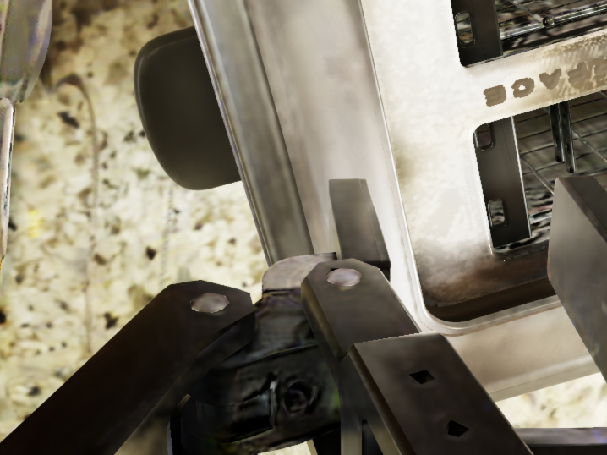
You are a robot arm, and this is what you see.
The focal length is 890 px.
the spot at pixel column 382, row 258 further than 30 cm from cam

no

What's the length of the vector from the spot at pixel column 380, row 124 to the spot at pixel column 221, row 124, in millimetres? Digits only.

67

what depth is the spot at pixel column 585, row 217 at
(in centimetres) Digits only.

14.9

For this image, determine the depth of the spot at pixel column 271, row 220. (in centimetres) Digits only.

21.7

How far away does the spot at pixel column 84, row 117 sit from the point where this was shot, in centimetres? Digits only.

39.6

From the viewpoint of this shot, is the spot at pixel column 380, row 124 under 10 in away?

yes

